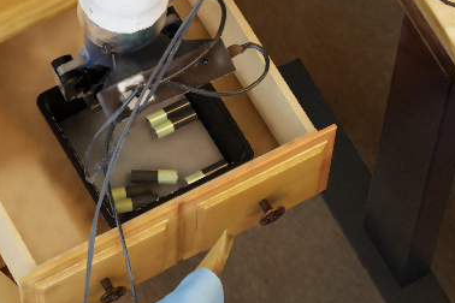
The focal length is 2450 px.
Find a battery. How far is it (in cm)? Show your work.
Pixel: (181, 118)
Opposite edges: (154, 133), (195, 112)
Size in pixels = sqrt((195 - 154)**2 + (133 - 112)**2) = 46 px
Real size ~ 5.0 cm
Distance = focal length * real size / size in pixels = 2450 * 5.0 / 46 = 266.3 cm
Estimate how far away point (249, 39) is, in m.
2.526
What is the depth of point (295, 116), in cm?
249.3
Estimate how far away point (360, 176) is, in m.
3.105
